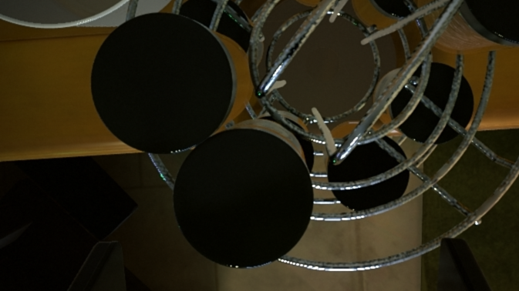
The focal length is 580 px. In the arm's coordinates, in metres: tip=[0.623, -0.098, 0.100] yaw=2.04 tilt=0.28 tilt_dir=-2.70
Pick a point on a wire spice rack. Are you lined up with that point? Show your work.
Wire spice rack: pixel (311, 58)
Where the gripper would land: (282, 236)
Offset right in the picture ~ 0.017 m
Offset up in the picture ~ 0.063 m
Picture right, in the arm's axes = (cos(yaw), sin(yaw)) = (cos(2.04), sin(2.04)) = (-0.452, 0.892)
Picture up, in the arm's axes = (-sin(yaw), cos(yaw)) = (-0.892, -0.452)
Move = offset right * picture right + offset up * picture up = 0.017 * (-0.452, 0.892) + 0.063 * (-0.892, -0.452) = (-0.064, -0.013) m
Target = tip + move = (0.623, -0.098) + (-0.064, -0.013) = (0.559, -0.111) m
Distance to move = sqrt((-0.064)**2 + (-0.013)**2) = 0.065 m
Lined up (within 0.02 m)? 0.065 >= 0.02, so no
